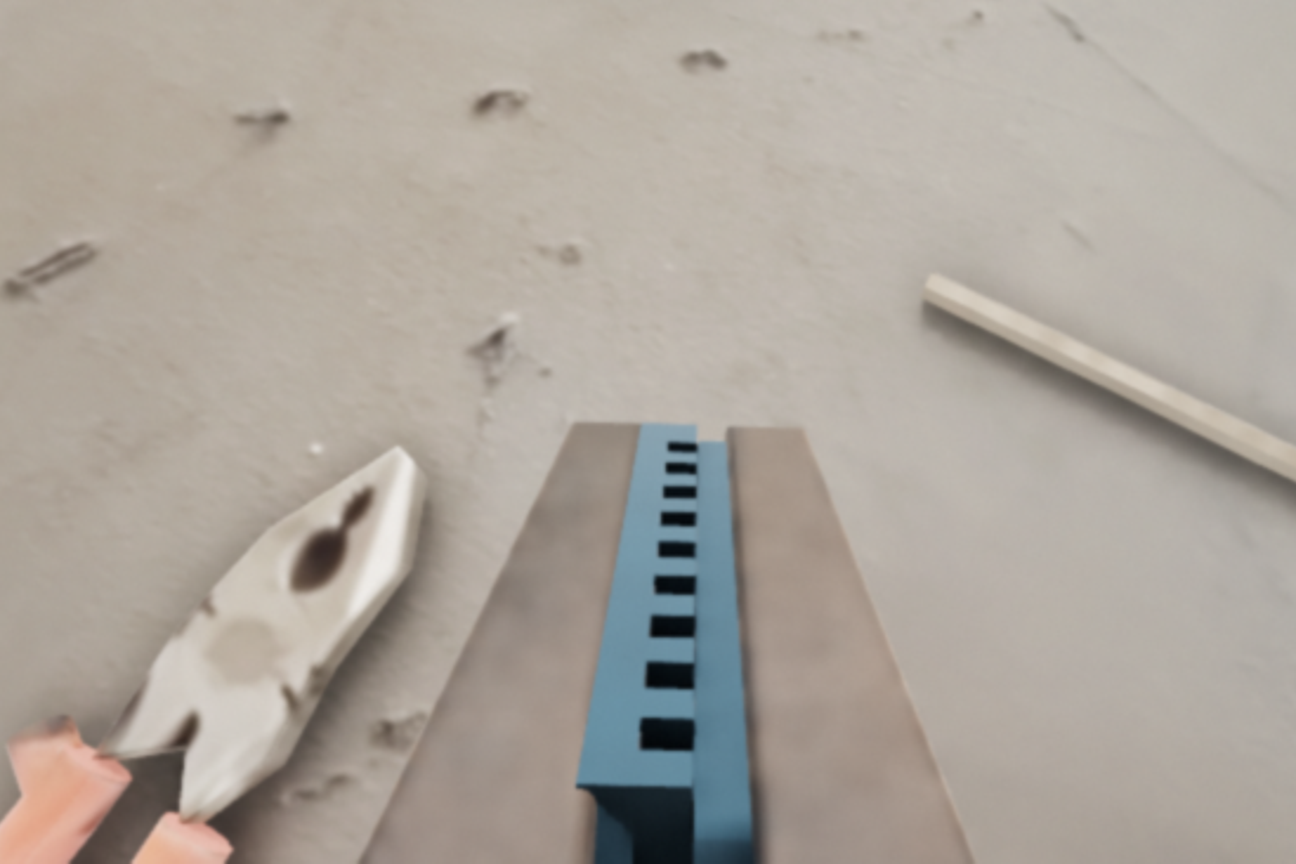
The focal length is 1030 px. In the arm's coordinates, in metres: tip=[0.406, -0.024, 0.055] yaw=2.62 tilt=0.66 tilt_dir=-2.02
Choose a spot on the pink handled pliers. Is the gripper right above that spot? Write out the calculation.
Pink handled pliers: at (293, 577)
Going straight down, the gripper lands at: (717, 706)
Error right in the image ~ -0.088 m
Error up in the image ~ 0.025 m
Image right, in the arm's axes = (cos(yaw), sin(yaw)) = (cos(2.62), sin(2.62)) = (-0.867, 0.498)
Image up, in the arm's axes = (-sin(yaw), cos(yaw)) = (-0.498, -0.867)
Move = error right * image right + error up * image up = -0.088 * (-0.867, 0.498) + 0.025 * (-0.498, -0.867) = (0.064, -0.065) m
Target = tip + move = (0.406, -0.024) + (0.064, -0.065) = (0.470, -0.089) m
Distance to move = sqrt(0.064**2 + (-0.065)**2) = 0.091 m
Lined up (within 0.02 m)? 0.091 >= 0.02, so no
